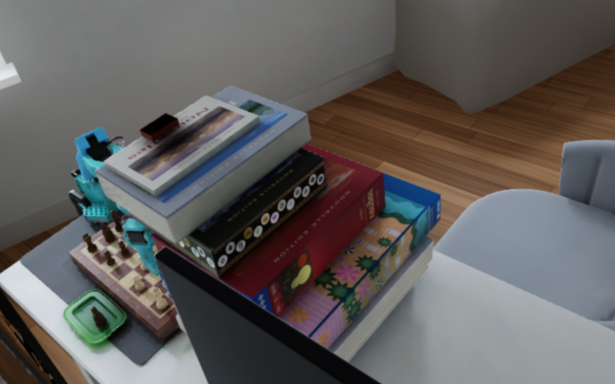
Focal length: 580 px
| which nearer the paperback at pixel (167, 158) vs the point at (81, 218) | the paperback at pixel (167, 158) |
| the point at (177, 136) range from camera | 750mm |
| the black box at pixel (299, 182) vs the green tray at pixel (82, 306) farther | the green tray |
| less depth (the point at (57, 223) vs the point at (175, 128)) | the point at (175, 128) |
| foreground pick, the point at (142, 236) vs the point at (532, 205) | the point at (142, 236) |
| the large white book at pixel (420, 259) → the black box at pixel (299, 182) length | 227mm |
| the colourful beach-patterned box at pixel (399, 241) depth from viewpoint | 796mm |
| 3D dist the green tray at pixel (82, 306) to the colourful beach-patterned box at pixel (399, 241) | 556mm |
